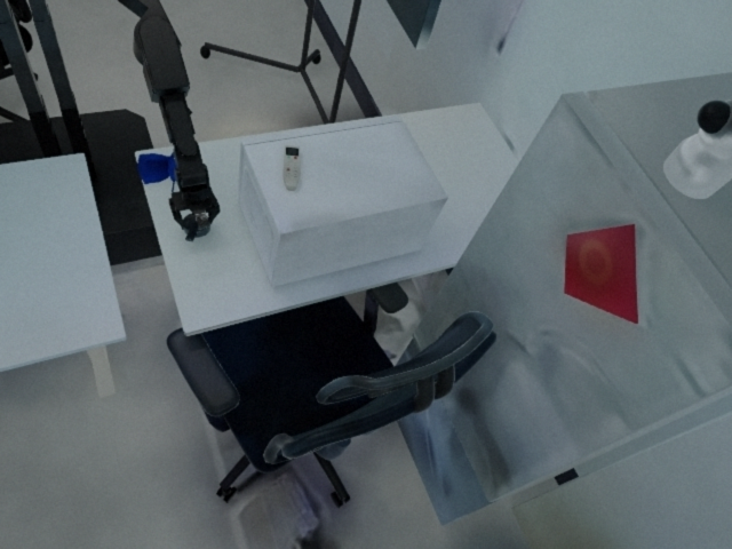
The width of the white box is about 0.51 meters.
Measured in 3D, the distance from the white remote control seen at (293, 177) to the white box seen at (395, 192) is 0.26 meters.
